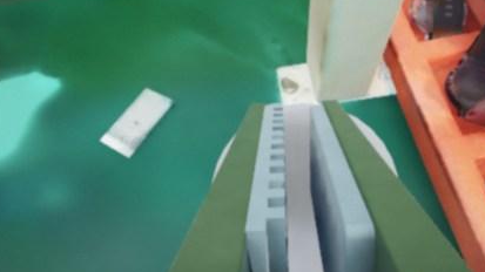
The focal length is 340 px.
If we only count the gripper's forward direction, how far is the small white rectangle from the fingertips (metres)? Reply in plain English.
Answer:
Close to 0.165 m.
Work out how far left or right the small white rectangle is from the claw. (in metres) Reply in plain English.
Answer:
Should be 0.104 m to the left.
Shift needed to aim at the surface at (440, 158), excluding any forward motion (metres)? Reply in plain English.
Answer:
Slide 0.096 m to the right and 0.058 m down.
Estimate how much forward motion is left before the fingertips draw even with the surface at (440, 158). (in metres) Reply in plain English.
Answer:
0.114 m along the approach axis.
